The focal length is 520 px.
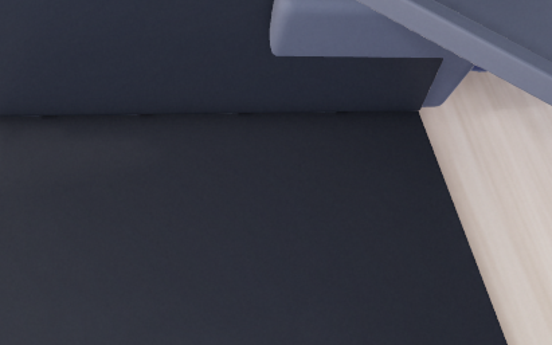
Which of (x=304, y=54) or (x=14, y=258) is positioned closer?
(x=14, y=258)

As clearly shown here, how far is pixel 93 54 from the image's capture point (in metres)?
0.373

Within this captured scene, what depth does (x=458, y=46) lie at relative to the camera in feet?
1.220

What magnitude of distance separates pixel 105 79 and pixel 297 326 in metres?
0.230

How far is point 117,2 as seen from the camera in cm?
35.1

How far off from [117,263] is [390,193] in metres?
0.225

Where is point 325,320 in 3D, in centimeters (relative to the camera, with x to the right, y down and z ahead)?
(3.5, 10.4, 37.1)

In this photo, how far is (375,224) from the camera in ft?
1.383

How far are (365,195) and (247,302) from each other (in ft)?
0.449

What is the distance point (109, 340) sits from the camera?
12.94 inches

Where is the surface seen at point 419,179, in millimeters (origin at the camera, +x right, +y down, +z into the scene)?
(121, 6, 456)

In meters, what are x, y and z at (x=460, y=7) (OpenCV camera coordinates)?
(0.128, -0.116, 0.381)

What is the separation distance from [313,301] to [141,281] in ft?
0.401

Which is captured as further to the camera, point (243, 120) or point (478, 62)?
point (243, 120)

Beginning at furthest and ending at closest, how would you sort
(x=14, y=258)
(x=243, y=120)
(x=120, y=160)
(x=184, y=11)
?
(x=243, y=120) → (x=120, y=160) → (x=184, y=11) → (x=14, y=258)

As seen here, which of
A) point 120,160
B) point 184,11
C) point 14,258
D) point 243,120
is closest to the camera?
point 14,258

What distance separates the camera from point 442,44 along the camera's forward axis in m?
0.377

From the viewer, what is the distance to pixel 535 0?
1.328ft

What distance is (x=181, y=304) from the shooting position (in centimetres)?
35.2

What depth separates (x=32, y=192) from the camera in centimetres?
36.6

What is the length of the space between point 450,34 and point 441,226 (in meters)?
0.154

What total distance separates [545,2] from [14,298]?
43.1 centimetres

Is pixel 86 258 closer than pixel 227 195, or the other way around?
pixel 86 258
